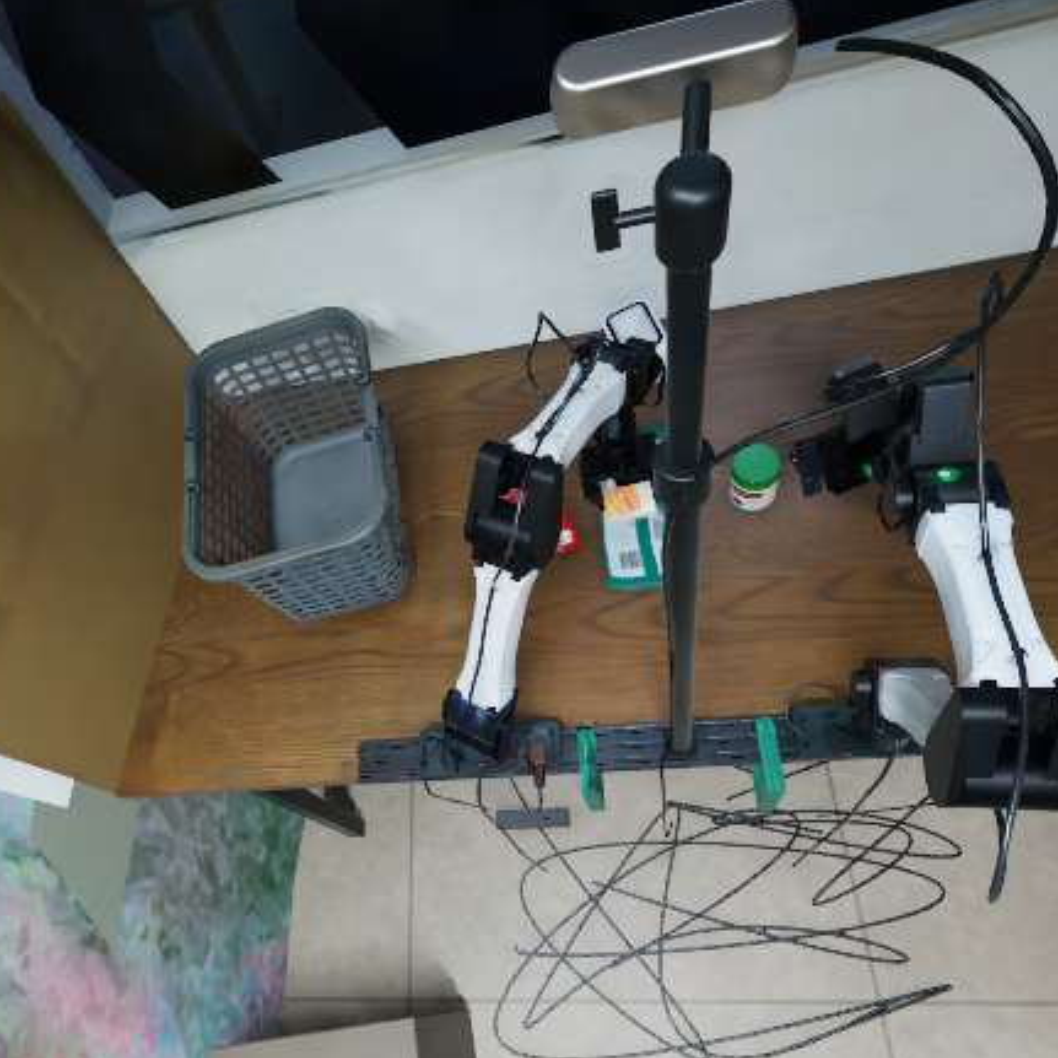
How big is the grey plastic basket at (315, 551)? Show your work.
Real size ≈ 46.8 cm
Opposite edges: (262, 326), (305, 620)
Apparent size = √((305 - 262)² + (620 - 326)²) = 297 px
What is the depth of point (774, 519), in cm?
116.6
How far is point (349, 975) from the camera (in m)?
1.756
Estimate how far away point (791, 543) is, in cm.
114.3
